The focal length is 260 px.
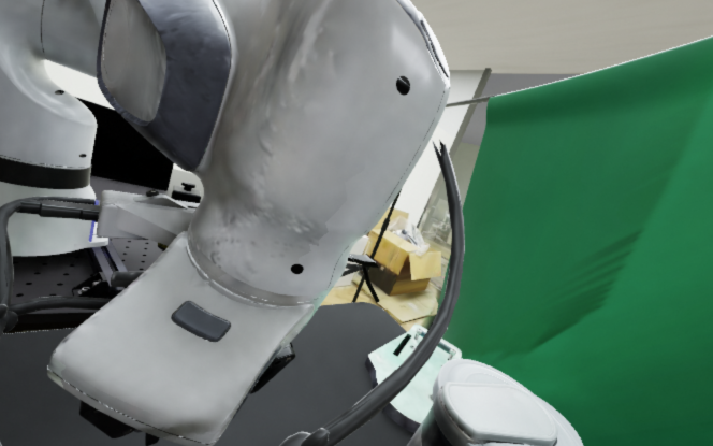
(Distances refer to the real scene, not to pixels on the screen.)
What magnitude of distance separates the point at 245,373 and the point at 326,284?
5.2 cm

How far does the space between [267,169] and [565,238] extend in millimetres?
692

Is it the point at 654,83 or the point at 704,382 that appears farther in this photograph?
the point at 654,83

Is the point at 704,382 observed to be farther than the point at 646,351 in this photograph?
No

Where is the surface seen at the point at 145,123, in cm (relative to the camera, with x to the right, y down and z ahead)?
(-8.8, -4.2, 12.0)

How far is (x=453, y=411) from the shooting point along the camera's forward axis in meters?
0.127

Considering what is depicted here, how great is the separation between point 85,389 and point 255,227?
7.4 centimetres

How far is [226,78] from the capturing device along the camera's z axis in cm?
10.9

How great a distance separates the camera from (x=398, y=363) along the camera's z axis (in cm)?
48.3

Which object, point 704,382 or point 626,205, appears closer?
point 704,382

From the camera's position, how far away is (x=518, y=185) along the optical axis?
0.757 meters

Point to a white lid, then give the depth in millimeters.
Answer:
(515,426), 130 millimeters

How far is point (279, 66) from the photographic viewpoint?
0.092m

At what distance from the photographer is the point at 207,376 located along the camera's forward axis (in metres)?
0.104

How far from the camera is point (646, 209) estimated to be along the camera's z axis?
43.0cm

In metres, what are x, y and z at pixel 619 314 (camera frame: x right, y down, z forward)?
(0.458, 0.158, 0.421)

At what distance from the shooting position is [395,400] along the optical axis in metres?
0.400

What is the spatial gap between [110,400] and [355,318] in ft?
1.832
